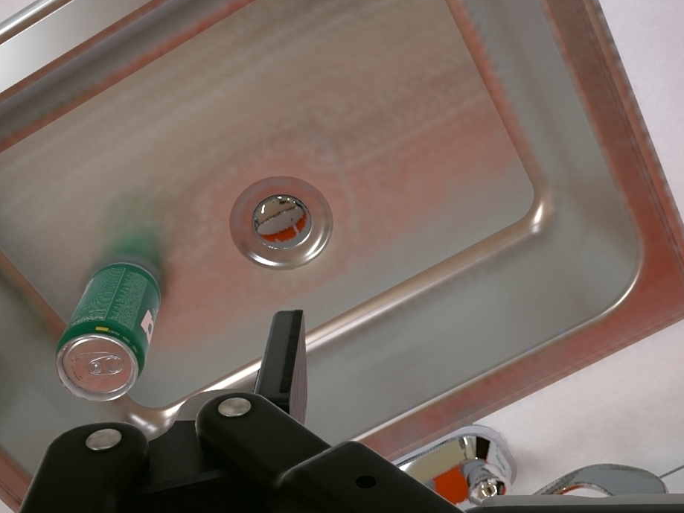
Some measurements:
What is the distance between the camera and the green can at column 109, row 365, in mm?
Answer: Approximately 483 mm
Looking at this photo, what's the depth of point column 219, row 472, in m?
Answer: Approximately 0.110 m
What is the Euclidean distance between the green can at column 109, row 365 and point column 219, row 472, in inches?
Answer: Approximately 15.6 in
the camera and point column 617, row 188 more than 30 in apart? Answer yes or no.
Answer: No
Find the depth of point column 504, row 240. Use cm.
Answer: Approximately 57.3 cm
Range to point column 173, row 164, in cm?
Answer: Approximately 53.1 cm
